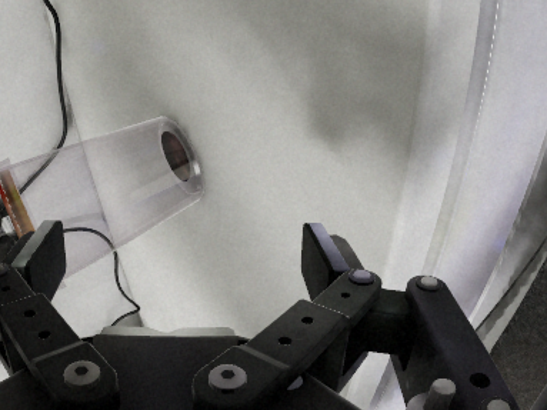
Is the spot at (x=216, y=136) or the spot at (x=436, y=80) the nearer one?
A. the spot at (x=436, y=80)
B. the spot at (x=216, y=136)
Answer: A.
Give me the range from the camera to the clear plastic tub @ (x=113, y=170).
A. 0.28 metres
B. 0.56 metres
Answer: A.
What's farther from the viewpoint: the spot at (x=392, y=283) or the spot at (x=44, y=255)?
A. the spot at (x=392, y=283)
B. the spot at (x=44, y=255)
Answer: A.
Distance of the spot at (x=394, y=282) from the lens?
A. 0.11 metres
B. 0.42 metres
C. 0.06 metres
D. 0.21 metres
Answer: D.
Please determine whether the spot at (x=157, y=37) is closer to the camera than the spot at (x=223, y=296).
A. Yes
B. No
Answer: A.
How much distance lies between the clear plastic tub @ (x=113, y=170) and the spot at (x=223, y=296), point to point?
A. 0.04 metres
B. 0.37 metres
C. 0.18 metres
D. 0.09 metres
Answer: C.
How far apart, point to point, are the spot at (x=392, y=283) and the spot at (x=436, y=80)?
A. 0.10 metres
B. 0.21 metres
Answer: A.
